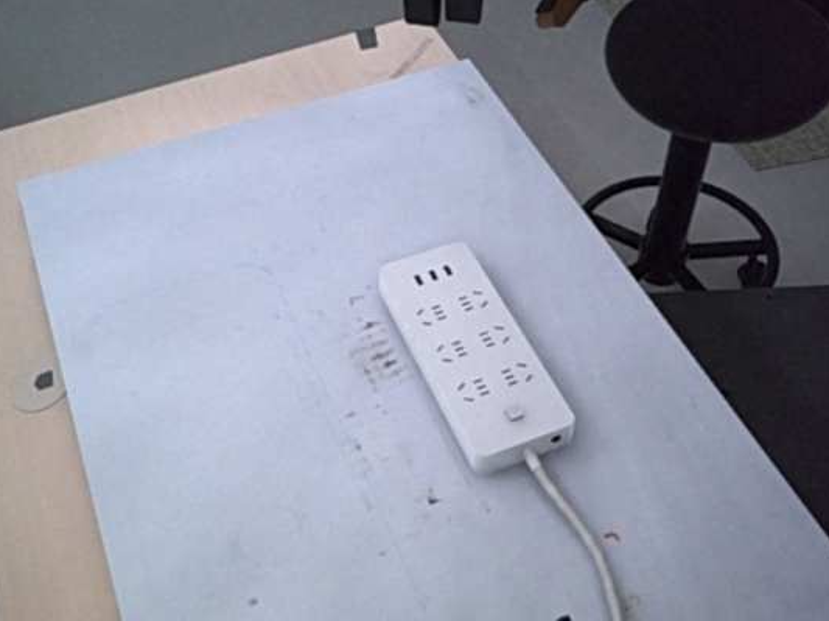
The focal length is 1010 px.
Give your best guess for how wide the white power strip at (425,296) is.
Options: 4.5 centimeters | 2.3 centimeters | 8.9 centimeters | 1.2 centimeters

8.9 centimeters

